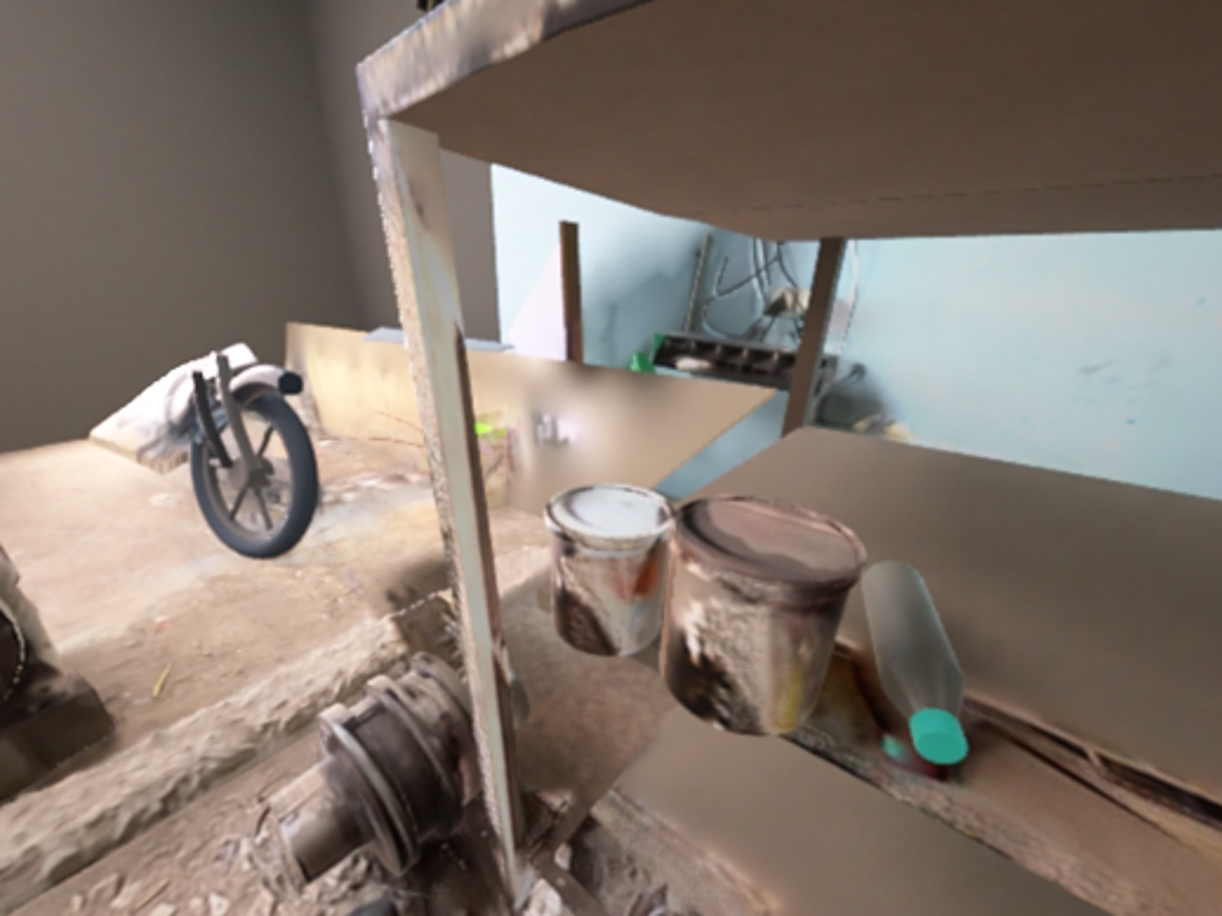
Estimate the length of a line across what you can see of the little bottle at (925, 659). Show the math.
Actual size ≈ 4.2 cm
Opposite edges: (881, 677), (951, 649)
Apparent size = √((951 − 881)² + (677 − 649)²) = 75 px
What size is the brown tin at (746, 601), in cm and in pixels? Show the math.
Actual size ≈ 14.2 cm
Opposite edges: (704, 720), (783, 499)
Apparent size = √((783 − 704)² + (720 − 499)²) = 235 px
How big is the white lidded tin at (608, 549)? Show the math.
Actual size ≈ 11.8 cm
Opposite edges: (608, 485), (608, 656)
Apparent size = 656 − 485 = 171 px
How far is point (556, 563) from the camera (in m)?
0.298
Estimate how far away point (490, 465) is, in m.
1.801
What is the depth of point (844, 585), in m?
0.217
